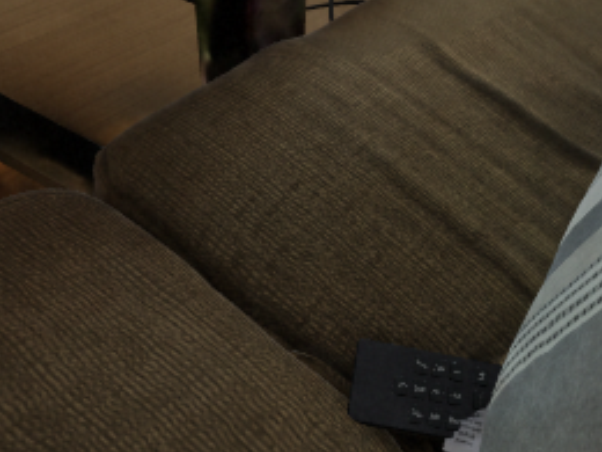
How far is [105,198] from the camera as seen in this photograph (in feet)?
1.512

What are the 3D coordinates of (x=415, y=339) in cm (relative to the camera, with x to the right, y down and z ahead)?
(6.5, 6.5, 36.8)

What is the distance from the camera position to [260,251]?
40.3 centimetres

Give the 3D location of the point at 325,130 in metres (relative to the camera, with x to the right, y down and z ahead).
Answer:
(0.019, -0.059, 0.454)

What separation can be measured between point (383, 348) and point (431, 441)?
54 mm

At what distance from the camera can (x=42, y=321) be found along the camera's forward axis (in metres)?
0.336

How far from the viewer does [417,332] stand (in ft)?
1.215

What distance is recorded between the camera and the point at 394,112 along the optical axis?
18.51 inches

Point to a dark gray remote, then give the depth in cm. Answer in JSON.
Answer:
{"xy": [413, 406], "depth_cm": 32.5}

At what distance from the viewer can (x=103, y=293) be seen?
358 millimetres

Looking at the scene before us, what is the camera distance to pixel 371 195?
421 millimetres

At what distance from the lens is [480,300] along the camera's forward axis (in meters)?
0.381
